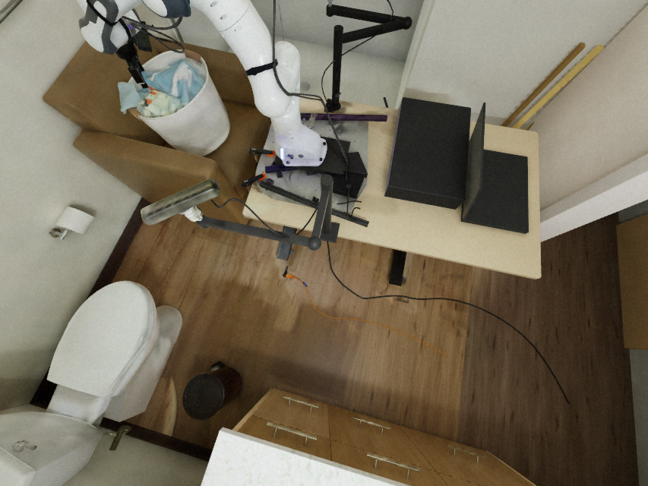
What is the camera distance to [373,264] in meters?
1.82

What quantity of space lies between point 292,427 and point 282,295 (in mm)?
807

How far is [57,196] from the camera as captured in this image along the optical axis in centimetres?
134.5

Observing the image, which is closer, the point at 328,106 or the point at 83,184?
the point at 328,106

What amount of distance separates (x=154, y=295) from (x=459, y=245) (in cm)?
181.2

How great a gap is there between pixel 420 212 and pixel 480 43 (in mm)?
823

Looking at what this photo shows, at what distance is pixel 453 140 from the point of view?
3.651 ft

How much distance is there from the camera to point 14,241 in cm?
122.2

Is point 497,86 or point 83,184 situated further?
point 83,184

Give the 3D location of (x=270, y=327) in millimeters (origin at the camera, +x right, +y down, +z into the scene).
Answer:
(-336, 535, 1697)

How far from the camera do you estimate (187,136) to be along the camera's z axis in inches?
52.71

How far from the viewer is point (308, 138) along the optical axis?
3.513ft

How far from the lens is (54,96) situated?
1.18 metres

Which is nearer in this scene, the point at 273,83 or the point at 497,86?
the point at 273,83

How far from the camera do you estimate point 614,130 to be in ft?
3.06

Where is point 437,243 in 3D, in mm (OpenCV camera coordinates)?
(455, 3, 1070)

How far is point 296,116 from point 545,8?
1.06 m
